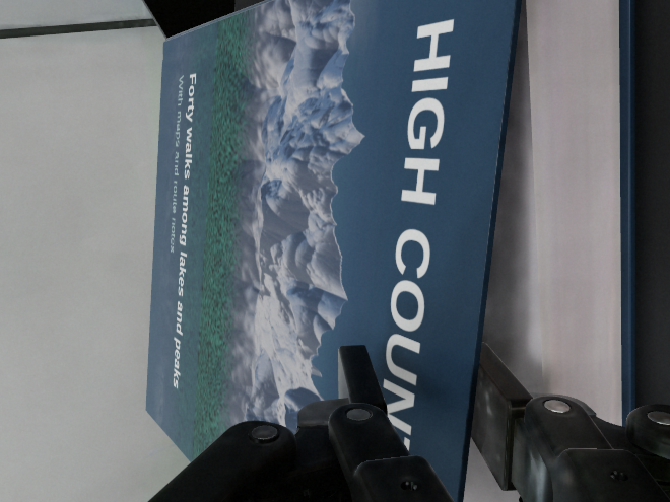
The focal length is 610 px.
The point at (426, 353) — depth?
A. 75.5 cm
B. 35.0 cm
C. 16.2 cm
C
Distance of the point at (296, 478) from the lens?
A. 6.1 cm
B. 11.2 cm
B
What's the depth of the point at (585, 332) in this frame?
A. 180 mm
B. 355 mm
A
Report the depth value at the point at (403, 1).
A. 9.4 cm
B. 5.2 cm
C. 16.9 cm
C
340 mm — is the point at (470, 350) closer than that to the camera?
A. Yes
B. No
A
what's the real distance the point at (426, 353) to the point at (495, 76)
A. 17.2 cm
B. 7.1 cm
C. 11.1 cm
B
